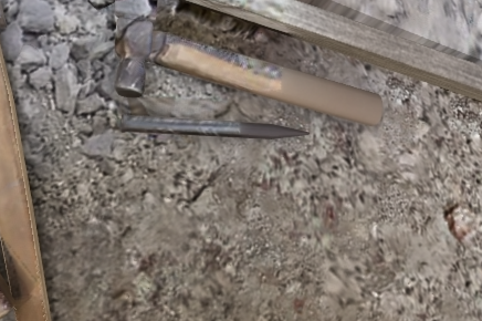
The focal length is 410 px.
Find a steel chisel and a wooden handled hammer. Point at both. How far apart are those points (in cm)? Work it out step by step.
Steel chisel: pixel (198, 124), depth ≈ 38.8 cm
Wooden handled hammer: pixel (147, 41), depth ≈ 36.6 cm
Difference in the image plane ≈ 8.8 cm
Depth difference = 38.8 - 36.6 = 2.2 cm
Straight-line distance = √(difference in the image plane² + depth difference²) = √(8.8² + 2.2²) = 9.1 cm
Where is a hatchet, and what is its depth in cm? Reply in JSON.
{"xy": [6, 166], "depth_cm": 33.6}
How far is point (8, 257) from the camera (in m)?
0.319
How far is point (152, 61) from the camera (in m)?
0.377
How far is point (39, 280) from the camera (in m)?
0.321
